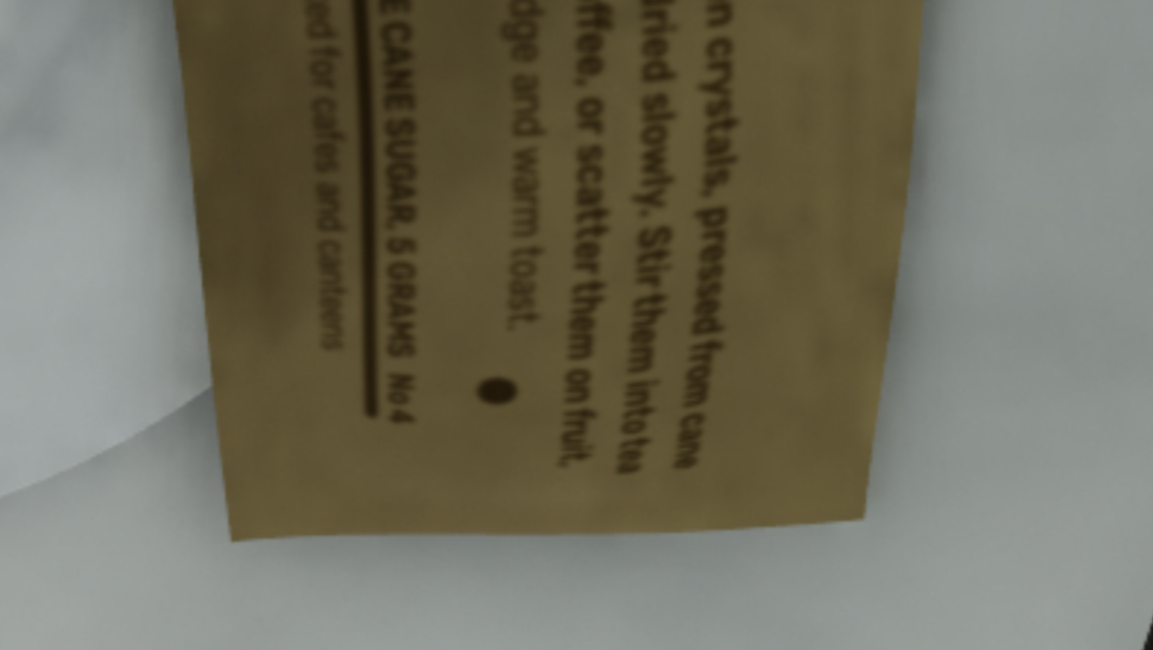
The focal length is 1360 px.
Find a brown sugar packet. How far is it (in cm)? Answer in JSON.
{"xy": [501, 106], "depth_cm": 8.6}
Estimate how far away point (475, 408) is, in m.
0.097
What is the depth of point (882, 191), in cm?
9.3
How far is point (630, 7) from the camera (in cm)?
8.2
